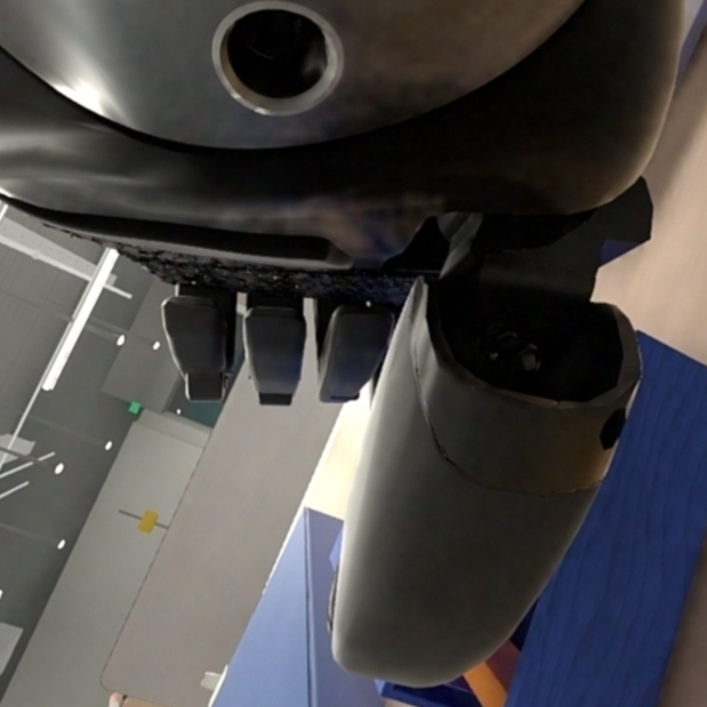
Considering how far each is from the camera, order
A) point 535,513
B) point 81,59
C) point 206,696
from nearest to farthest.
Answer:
1. point 81,59
2. point 535,513
3. point 206,696

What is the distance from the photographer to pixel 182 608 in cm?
106.3

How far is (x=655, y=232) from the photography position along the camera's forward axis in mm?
144

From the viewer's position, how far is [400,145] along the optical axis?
23 millimetres

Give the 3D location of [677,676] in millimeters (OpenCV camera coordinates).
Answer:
(66, 66, 85)

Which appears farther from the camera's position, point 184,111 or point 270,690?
point 270,690

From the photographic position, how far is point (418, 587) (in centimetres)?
4.7

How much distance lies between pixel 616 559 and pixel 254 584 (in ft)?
3.94

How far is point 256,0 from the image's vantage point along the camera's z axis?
0.047 ft

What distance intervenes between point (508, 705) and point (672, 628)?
3.8 cm

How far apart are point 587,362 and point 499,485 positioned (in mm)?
23

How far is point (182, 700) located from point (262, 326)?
54.36 inches

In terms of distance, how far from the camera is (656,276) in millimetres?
135

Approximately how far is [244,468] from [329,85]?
3.806 feet

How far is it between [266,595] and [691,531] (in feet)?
0.92

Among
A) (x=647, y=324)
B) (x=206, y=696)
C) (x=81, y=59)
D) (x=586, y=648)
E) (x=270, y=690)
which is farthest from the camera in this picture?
(x=206, y=696)

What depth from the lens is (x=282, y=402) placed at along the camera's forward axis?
127 millimetres

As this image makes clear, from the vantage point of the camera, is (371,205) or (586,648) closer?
(371,205)

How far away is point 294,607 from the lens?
0.23 meters

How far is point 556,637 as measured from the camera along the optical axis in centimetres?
8.1

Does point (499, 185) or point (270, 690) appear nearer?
point (499, 185)

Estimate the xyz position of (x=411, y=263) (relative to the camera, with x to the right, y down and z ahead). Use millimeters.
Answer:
(11, -18, 83)

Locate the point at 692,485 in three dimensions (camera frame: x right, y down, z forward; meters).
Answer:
(0.073, 0.028, 0.090)
